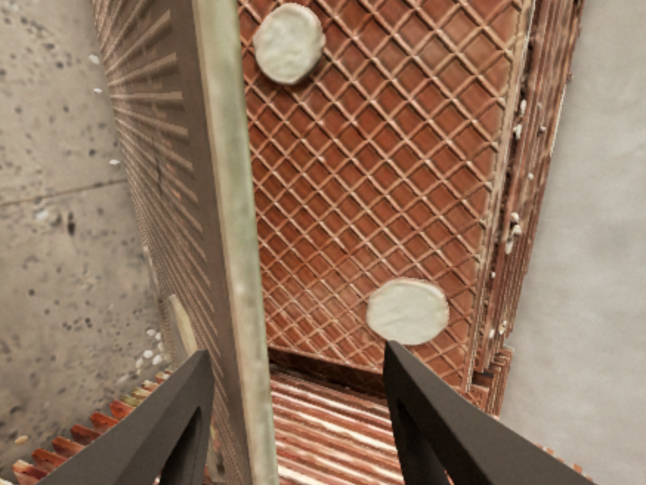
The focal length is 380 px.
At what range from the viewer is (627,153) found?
0.242m

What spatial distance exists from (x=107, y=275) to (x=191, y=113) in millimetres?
262

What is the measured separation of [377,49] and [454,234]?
0.111m

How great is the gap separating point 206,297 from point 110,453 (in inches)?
1.74

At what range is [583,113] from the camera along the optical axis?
249 millimetres

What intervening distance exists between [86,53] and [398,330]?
278mm

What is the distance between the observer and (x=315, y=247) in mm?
259

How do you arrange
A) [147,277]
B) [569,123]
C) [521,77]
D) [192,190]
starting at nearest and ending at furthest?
[192,190] < [521,77] < [569,123] < [147,277]

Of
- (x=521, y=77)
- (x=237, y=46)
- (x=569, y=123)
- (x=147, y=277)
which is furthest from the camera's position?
(x=147, y=277)

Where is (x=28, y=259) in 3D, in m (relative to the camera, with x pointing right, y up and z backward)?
(-0.197, -0.011, -0.239)

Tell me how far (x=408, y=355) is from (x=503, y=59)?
163 mm

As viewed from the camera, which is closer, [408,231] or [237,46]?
[237,46]

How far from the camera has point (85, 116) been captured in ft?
0.809

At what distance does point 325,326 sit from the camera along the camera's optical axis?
281 mm

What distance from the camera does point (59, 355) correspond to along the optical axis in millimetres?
268

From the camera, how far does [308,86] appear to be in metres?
0.222

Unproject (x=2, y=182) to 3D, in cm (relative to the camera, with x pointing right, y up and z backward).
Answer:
(-19.8, 3.7, -21.9)

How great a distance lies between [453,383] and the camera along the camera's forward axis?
0.265m

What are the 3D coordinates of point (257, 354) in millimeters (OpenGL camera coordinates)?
(-15, -25, -83)

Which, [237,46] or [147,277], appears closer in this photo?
[237,46]

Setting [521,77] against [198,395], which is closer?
[198,395]

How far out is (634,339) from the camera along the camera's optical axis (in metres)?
0.272

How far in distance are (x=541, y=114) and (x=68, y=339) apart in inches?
13.80
